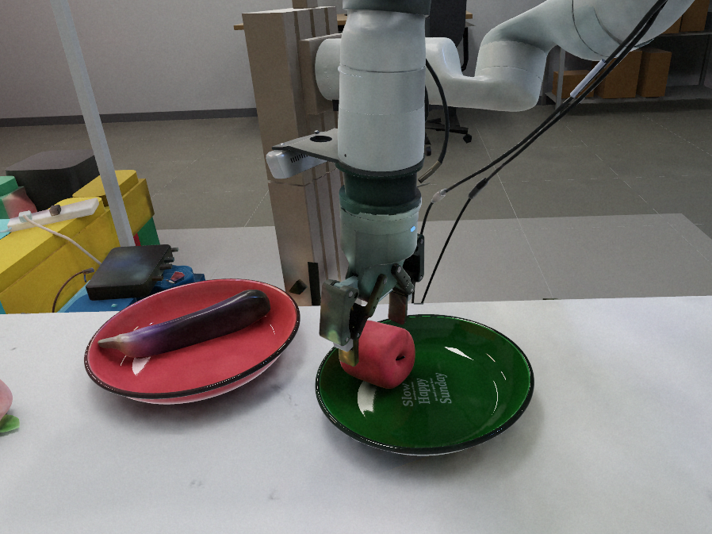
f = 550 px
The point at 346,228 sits 19.6 inches from the camera.
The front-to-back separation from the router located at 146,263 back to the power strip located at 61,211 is 14.9 inches.
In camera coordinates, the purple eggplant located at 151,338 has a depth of 26.5 inches.
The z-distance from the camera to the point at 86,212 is 68.9 inches.
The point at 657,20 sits 19.6 inches from the camera.
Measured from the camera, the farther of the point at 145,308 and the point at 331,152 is the point at 145,308.
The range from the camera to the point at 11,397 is 24.2 inches.
